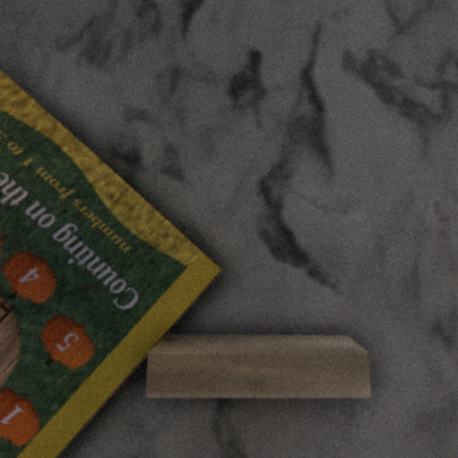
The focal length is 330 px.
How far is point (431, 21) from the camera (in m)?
0.158
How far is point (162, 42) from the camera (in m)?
0.155
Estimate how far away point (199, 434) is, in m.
0.131
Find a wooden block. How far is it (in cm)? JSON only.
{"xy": [256, 360], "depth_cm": 11.1}
